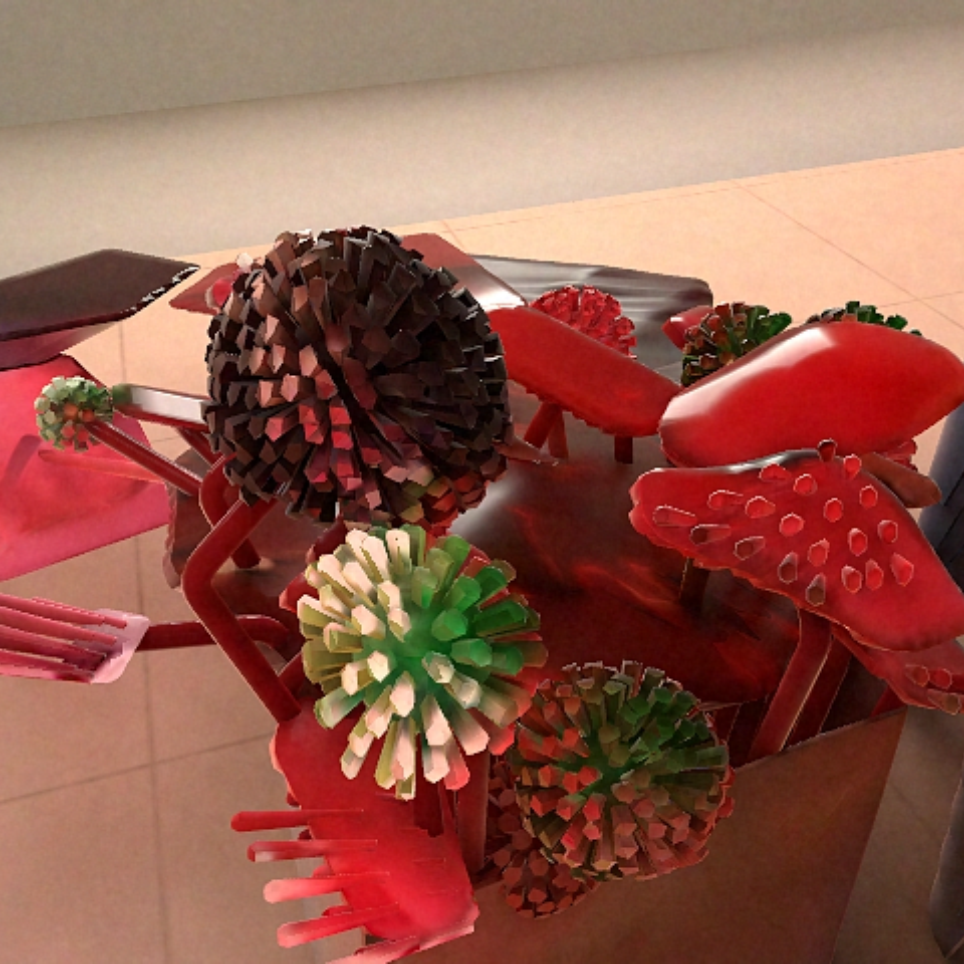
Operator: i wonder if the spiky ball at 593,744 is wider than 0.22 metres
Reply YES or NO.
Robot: NO
